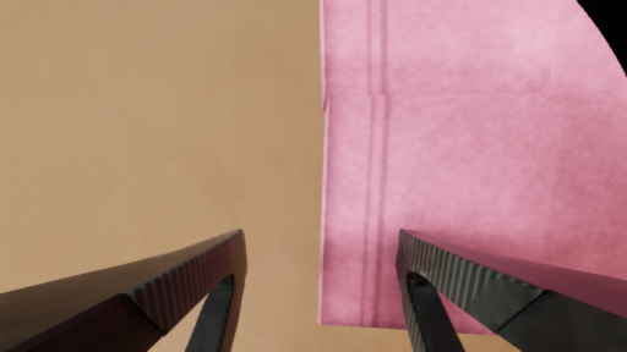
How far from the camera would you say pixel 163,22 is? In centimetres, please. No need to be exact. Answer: I'd say 33 cm.
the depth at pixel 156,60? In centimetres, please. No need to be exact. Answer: I'd estimate 32 cm.
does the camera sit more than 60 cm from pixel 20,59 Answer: No.
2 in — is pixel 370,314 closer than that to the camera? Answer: No.
